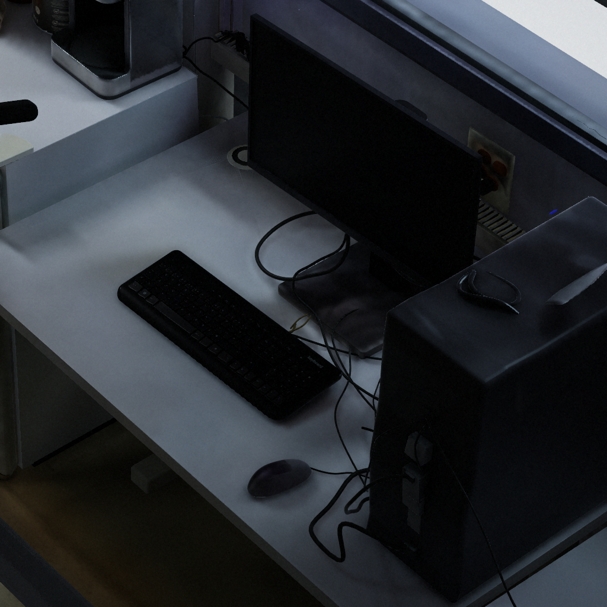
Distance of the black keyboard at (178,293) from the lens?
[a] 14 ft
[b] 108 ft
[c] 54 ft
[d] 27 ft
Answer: a
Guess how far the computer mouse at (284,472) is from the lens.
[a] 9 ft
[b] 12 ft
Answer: b
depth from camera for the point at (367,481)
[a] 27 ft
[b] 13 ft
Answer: b
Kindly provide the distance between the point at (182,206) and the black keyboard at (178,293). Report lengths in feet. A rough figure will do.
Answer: 1 ft
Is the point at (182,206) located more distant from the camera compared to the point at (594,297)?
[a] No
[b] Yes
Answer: b
